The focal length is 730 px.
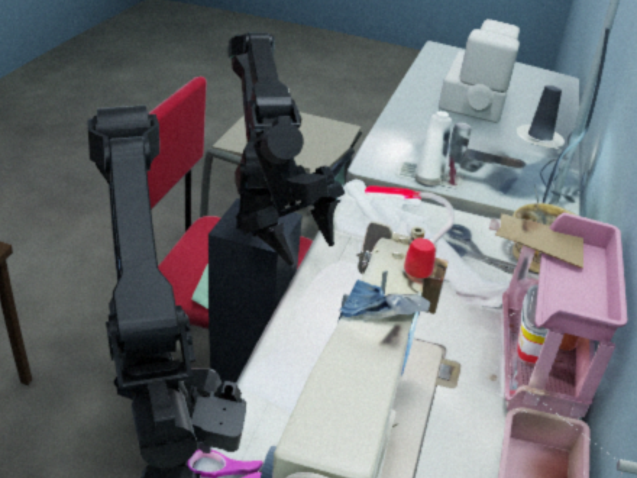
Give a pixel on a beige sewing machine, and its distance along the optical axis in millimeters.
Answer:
(336, 438), 701 millimeters

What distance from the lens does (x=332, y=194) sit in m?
1.226

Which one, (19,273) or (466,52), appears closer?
(466,52)

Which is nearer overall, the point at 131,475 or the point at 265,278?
the point at 265,278

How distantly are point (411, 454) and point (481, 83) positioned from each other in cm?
123.8

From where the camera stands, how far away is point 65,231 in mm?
2599

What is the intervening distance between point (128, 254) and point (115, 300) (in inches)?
2.00

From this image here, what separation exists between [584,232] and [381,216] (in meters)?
0.435

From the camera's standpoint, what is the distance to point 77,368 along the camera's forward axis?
6.735 ft

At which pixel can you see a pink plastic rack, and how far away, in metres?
(579, 374), 1.087 metres

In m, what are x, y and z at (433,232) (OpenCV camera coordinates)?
(0.222, -0.013, 1.397)

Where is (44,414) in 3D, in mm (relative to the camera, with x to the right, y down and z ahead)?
(-772, 467, 1896)

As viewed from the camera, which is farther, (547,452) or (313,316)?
(313,316)

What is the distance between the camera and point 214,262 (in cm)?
139.1

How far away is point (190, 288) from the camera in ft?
5.878

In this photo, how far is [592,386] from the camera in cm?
96.1

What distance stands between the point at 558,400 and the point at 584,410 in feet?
0.138

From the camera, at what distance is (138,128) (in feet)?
2.705

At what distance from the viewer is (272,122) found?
1.166 metres
